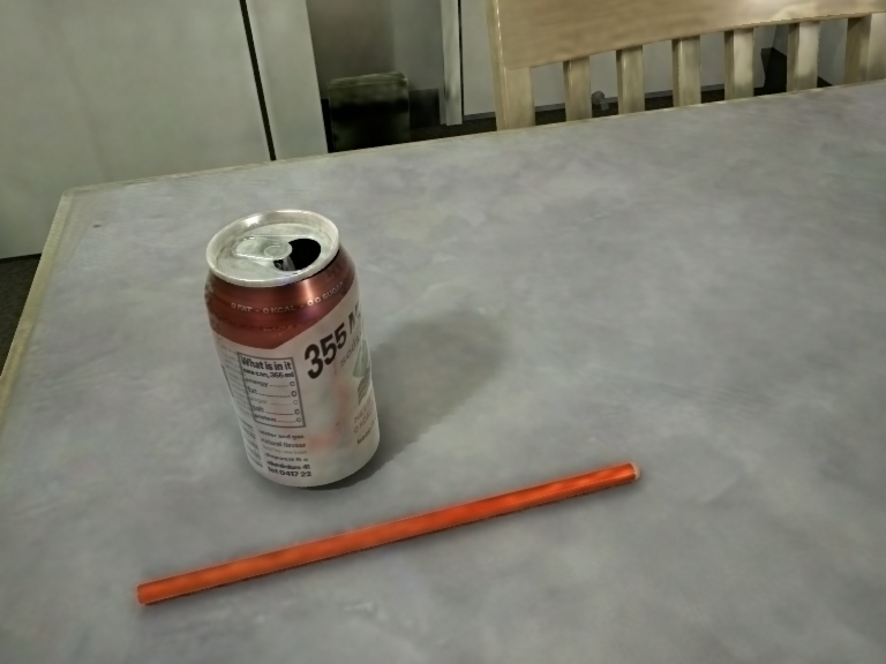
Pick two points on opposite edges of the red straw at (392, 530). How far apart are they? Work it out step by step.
Physical size ~ 22.9 cm
Endpoints: (137, 595), (638, 469)
Apparent size = sqrt((638 - 137)**2 + (595 - 469)**2) = 517 px
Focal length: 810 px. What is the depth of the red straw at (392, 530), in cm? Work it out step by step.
Depth = focal length * physical size / apparent size = 810 * 22.9 / 517 = 35.9 cm
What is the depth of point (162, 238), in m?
0.58
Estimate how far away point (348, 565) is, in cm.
35.6
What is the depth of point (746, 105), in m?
0.71
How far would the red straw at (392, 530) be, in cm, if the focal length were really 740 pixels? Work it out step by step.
Depth = focal length * physical size / apparent size = 740 * 22.9 / 517 = 32.8 cm
